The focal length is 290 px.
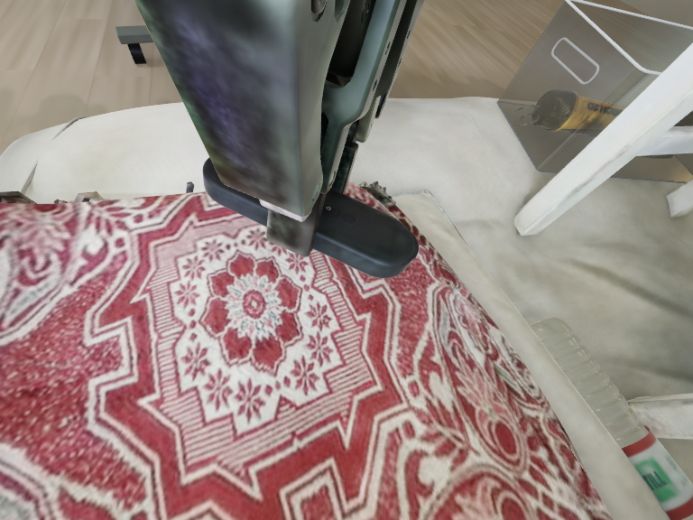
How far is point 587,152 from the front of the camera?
30.1 centimetres

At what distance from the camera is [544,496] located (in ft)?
0.467

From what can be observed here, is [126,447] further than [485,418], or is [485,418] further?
[485,418]

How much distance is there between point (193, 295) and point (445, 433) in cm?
14.2

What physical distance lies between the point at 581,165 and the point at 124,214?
40.7 centimetres

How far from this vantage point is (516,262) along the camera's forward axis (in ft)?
1.265

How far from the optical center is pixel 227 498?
11.3cm

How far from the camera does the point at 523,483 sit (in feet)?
0.466

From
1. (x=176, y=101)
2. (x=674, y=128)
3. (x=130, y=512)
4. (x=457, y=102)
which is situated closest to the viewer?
(x=130, y=512)

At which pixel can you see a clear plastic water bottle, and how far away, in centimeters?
[687, 498], 19.7 centimeters

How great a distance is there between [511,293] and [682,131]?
218mm

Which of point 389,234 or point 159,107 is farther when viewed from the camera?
point 159,107

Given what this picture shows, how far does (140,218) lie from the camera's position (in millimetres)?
175

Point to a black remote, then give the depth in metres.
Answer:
(378, 241), 0.136 metres

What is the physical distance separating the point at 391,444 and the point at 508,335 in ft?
0.425

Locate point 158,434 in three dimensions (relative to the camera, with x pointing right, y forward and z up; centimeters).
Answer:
(-7.9, 11.9, -7.3)

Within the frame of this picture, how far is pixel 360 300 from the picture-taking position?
16.6cm

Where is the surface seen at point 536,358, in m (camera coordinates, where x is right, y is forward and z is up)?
(0.135, 0.212, -0.071)

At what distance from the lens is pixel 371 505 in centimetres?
12.3
